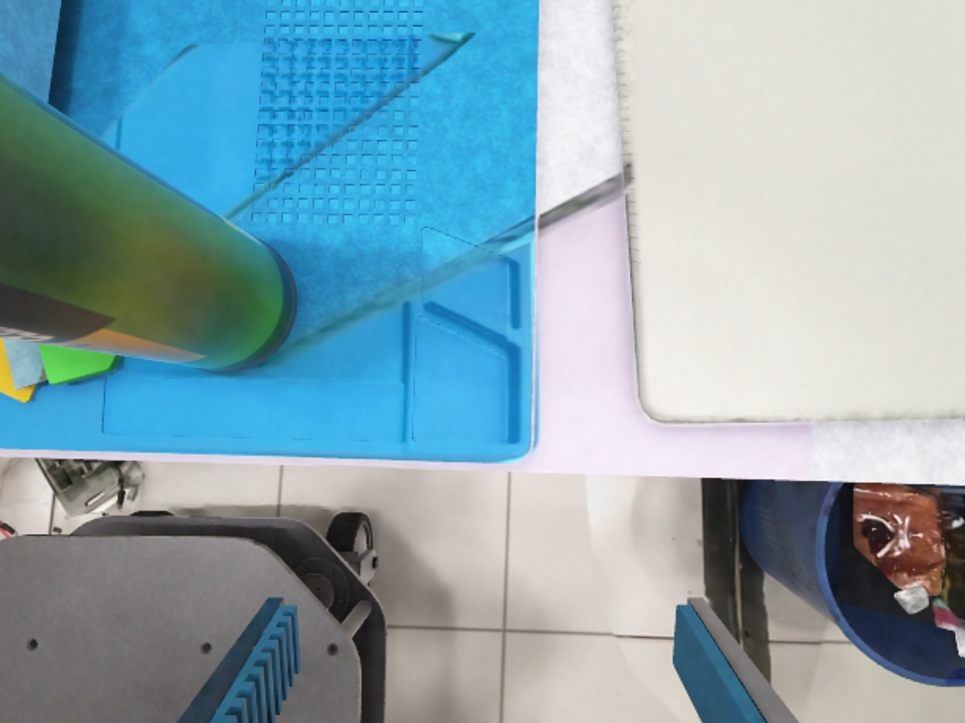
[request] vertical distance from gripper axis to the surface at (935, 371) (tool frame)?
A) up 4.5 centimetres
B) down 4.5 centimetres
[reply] A)
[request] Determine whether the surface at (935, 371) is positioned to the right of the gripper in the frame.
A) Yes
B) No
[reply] A)
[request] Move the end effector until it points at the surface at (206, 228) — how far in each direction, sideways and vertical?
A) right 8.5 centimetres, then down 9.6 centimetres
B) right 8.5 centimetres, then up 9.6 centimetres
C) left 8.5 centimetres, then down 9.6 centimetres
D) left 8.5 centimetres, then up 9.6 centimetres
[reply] D)
